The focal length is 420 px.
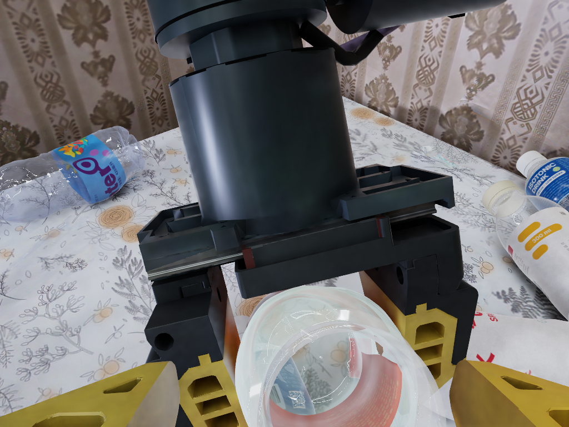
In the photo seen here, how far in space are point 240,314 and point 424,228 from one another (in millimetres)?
262

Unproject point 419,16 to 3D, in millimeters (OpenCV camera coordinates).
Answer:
(48, -70, 149)

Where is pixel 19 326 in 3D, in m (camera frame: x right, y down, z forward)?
(-0.233, 0.099, 0.367)

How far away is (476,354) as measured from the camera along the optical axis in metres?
0.293

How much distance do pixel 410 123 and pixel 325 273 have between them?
578 millimetres

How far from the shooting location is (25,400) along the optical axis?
12.48 inches

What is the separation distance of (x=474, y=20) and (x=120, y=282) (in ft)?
1.664

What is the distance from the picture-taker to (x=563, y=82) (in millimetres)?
468

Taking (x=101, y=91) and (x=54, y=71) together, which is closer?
(x=54, y=71)

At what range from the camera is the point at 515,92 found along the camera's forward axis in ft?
1.677

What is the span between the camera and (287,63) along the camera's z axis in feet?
0.388

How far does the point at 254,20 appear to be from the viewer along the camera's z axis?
4.85 inches

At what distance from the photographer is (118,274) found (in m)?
0.413

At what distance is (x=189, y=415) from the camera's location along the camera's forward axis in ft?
0.473

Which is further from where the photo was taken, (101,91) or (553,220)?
(101,91)

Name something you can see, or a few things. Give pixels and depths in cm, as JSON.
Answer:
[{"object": "large plastic bottle", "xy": [21, 195], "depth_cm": 44.0}]

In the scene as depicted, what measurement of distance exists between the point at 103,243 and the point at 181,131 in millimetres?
352

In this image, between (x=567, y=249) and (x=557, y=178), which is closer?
(x=567, y=249)
